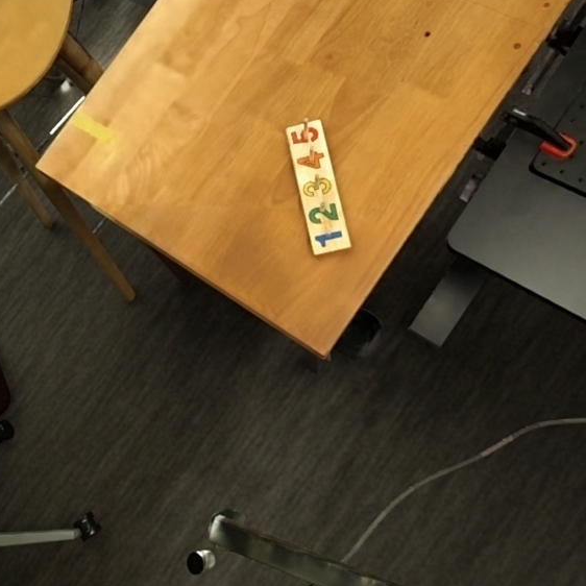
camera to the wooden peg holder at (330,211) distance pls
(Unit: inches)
33.0

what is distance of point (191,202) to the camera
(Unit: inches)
34.1

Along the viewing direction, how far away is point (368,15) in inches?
36.8

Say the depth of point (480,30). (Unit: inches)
36.1

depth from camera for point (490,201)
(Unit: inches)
33.2

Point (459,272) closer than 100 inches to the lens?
yes

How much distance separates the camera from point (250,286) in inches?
32.6

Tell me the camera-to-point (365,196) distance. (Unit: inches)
33.7

